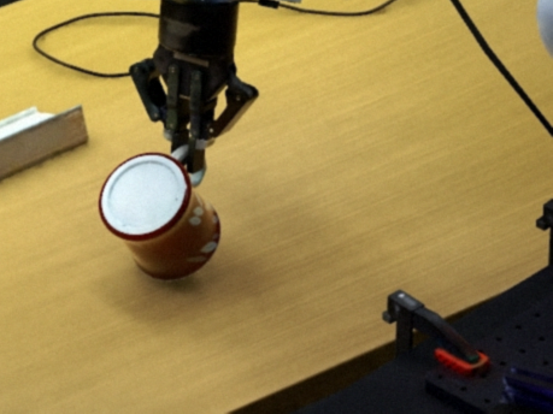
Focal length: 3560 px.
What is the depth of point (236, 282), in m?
3.41
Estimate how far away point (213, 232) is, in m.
3.40
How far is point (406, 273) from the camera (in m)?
3.42
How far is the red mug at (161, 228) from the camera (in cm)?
347.8
